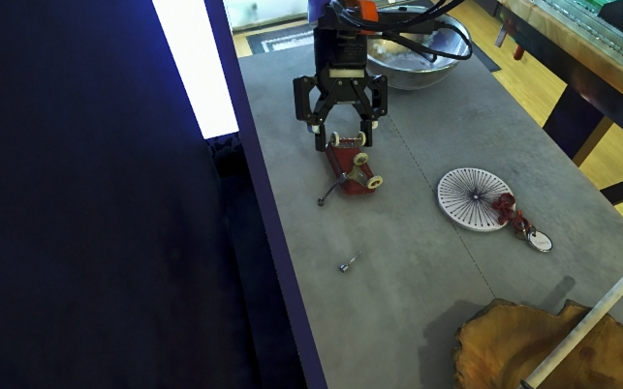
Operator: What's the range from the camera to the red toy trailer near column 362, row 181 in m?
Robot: I'd estimate 0.520 meters.
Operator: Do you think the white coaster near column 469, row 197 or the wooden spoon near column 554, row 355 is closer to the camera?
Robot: Closer: the wooden spoon
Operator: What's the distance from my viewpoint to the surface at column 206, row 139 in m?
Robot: It's roughly 1.365 meters from the lens.
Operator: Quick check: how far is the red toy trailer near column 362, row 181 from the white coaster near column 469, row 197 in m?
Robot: Around 0.149 meters.
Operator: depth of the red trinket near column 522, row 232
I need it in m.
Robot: 0.490 meters, roughly.
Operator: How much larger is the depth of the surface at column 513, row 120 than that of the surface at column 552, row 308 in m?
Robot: Around 0.176 meters, I think.
